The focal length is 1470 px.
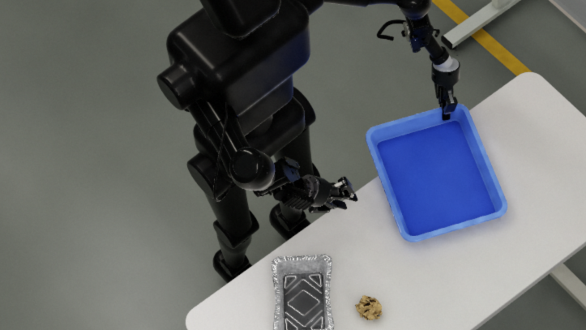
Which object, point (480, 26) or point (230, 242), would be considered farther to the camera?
point (480, 26)

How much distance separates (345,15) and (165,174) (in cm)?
87.0

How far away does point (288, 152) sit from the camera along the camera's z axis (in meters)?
4.003

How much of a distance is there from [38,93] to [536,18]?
1.749 meters

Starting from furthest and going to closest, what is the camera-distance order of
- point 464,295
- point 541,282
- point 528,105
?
point 541,282 > point 528,105 > point 464,295

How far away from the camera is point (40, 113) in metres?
5.058

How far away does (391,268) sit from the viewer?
149.61 inches

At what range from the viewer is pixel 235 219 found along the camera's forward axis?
13.244ft

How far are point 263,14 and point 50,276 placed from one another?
1.861m

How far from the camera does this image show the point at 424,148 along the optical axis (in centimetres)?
397.0

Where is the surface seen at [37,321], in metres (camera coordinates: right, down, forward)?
(-0.808, 0.495, 4.653)

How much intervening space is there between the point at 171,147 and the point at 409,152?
1.218 meters

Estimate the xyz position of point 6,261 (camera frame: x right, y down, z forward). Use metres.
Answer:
(-0.931, 0.313, 4.773)

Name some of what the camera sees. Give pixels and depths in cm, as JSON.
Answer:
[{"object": "brown crumpled paper ball", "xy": [366, 304], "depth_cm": 370.9}, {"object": "silver foil tray", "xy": [299, 292], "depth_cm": 378.5}, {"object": "blue tray", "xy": [455, 191], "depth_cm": 389.6}]

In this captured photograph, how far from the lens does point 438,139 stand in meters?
3.982

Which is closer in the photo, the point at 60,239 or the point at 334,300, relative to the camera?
the point at 334,300

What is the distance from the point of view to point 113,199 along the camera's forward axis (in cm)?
486.0

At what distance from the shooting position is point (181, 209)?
15.810 feet
